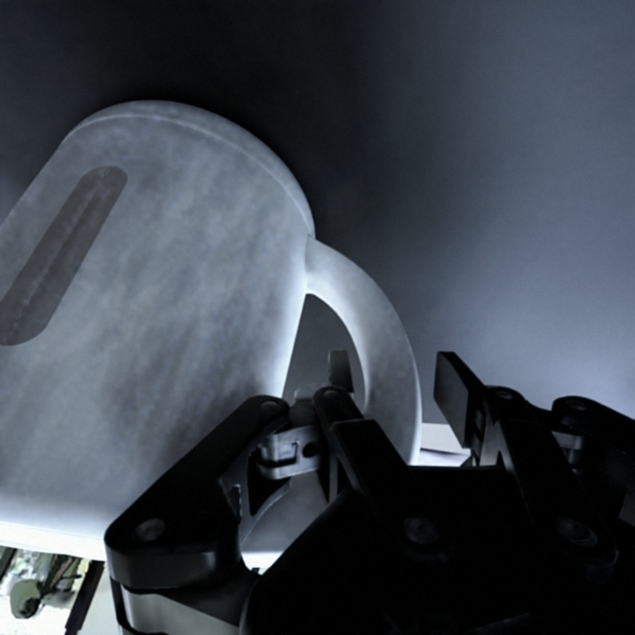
The camera sees pixel (603, 366) at a depth of 288 millimeters.
The depth of pixel (564, 235) is 201 millimeters.
In this image, the depth of pixel (172, 202) is roughly 140 millimeters.
From the lens, pixel (44, 251) is about 123 millimeters away.
Relative to the camera, pixel (124, 497) sits at a depth of 100 millimeters.
Looking through the camera, pixel (319, 491) is about 132 millimeters away.
The distance from the camera to pixel (130, 237) comes out to 129 millimeters.
The estimated distance from pixel (564, 235) to pixel (172, 202) is 180 millimeters.
